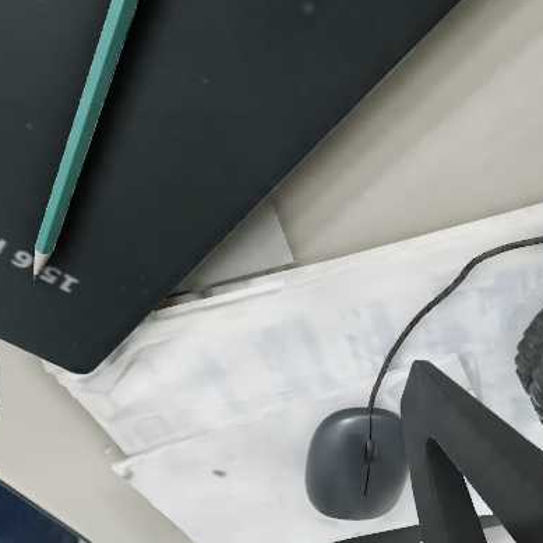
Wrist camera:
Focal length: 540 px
Tell me the along-axis distance from the gripper's tips to the dark grey mouse at pixel <351, 482>. In cm, please. Digits only.
9.5
For the TCP to reach the green pencil at pixel <74, 158>, what translation is needed in the TCP frame, in cm? Digits only. Count right and down and forward as positive.
(-4.7, -1.2, 8.3)
What is the projected distance from the fingertips to the black mouse cable at pixel <411, 325> along the approach direction, in cm? Digits only.
11.2
Which is more near to the fingers, the spot at <268, 497> or the spot at <367, 303>?
spot at <367, 303>
How far ahead of the fingertips, in the direction they point, is the spot at <313, 293>, in cm? Digits only.
11.3
sideways and vertical correction to aim the gripper at the dark grey mouse at pixel <351, 482>, in cm? Digits only. Positive means right and down.
(6.8, 17.5)
